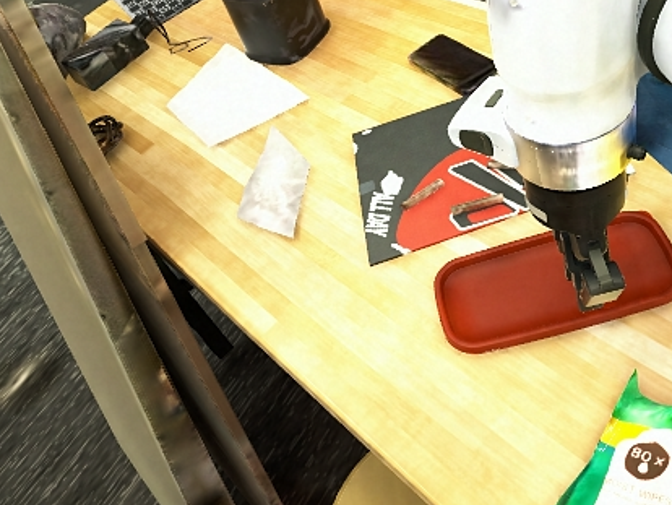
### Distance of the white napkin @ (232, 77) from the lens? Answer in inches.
44.2

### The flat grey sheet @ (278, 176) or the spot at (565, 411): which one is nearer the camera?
spot at (565, 411)

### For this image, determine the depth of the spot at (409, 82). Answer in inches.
38.7

